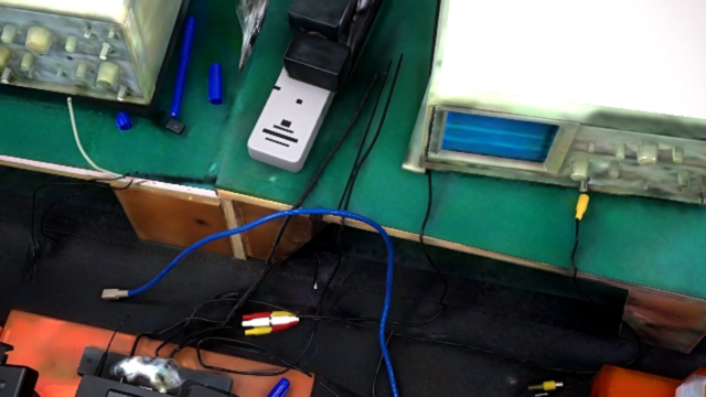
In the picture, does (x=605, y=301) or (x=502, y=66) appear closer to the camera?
(x=502, y=66)

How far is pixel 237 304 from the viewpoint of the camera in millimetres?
1084

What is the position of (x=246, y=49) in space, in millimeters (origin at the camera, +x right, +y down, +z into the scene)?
(-117, -164, 1043)

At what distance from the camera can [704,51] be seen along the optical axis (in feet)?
2.858

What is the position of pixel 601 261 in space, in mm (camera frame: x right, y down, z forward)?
(244, 62, 932)

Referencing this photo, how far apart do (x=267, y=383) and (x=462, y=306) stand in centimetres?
24.1

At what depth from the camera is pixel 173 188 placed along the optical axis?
0.991m

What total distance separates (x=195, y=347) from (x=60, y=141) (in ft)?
0.903

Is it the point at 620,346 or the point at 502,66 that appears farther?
the point at 620,346

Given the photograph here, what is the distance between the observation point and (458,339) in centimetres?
108.6

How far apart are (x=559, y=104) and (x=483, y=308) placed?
13.12 inches

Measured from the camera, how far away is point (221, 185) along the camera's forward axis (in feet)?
3.170

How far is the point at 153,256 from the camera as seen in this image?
1.128 m

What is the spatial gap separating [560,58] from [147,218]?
19.50 inches

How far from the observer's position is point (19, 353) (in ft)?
3.517

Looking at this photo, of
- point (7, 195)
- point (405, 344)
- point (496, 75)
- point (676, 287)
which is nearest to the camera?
point (496, 75)

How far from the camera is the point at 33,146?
100.2 centimetres
